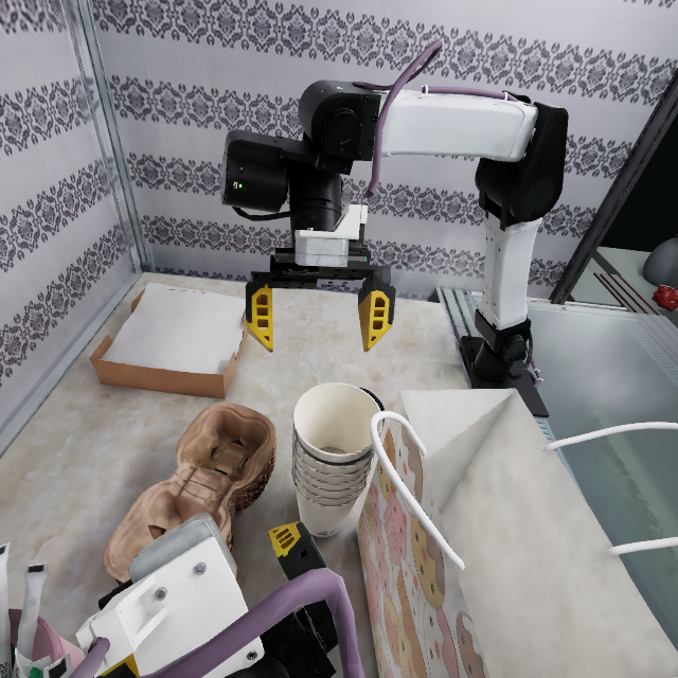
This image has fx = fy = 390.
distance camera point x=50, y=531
Point x=50, y=531 sits 18.4 in from the camera.
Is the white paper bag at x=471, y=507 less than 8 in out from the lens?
nope
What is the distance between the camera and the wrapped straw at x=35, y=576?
In camera coordinates, the wrapped straw at x=35, y=576 has a depth of 10.6 in.
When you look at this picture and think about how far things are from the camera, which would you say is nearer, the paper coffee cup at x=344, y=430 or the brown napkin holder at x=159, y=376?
The paper coffee cup at x=344, y=430 and the brown napkin holder at x=159, y=376 differ in depth, and the closer of them is the paper coffee cup.
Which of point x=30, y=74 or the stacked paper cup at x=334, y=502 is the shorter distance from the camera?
Of the two, point x=30, y=74 and the stacked paper cup at x=334, y=502, the one nearest the camera is the stacked paper cup at x=334, y=502.
